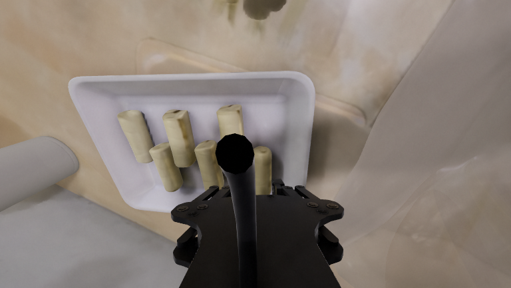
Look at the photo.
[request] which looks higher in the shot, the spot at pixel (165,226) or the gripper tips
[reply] the gripper tips
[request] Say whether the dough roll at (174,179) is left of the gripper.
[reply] yep
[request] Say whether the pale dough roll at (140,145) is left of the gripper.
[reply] yep
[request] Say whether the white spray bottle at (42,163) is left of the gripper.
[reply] yep
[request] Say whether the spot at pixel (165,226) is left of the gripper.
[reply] yep
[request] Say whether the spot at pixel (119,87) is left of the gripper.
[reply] yep
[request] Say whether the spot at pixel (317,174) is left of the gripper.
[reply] nope
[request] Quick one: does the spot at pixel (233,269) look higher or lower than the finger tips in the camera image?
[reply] lower
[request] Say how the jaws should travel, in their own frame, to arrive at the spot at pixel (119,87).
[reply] 139 mm to the left; 98 mm up; 14 mm forward
